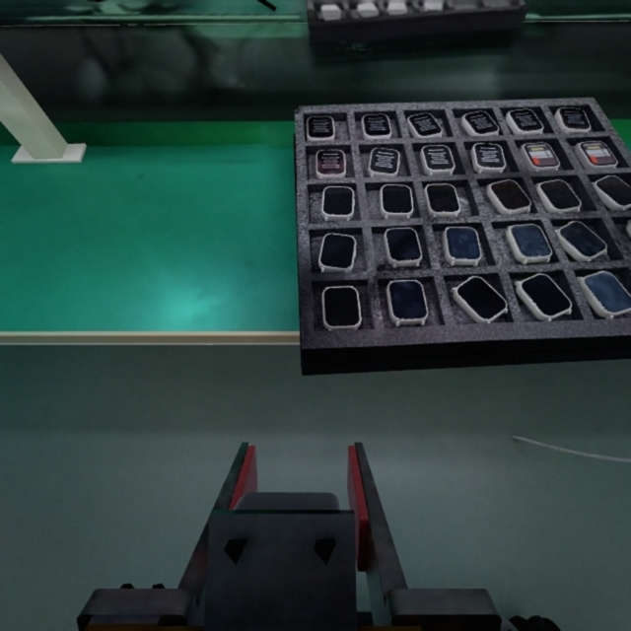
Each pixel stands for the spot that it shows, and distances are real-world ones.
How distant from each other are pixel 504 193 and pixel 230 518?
1.515 ft

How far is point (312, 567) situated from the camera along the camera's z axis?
0.062m

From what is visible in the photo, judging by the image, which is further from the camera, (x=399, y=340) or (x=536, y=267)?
(x=536, y=267)

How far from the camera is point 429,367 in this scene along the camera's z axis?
38.6 cm

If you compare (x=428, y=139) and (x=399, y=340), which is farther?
(x=428, y=139)

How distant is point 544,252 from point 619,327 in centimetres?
10.1

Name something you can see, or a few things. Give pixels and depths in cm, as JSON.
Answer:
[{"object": "smartwatch", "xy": [439, 199], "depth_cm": 40.6}]

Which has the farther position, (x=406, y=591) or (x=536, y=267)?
(x=536, y=267)

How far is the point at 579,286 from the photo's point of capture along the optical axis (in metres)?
0.351

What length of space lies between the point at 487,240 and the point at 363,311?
0.164 m

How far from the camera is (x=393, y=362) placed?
36.3 cm

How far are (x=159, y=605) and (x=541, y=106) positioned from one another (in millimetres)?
648

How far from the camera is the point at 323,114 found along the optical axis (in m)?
0.480

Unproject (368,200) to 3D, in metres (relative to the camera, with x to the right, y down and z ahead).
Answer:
(0.066, -0.143, 0.423)

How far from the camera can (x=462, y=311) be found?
35.4 cm

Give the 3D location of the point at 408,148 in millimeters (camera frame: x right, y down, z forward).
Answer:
(122, -219, 445)

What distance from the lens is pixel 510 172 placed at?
44.3cm

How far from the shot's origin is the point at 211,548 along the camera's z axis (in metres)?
0.062
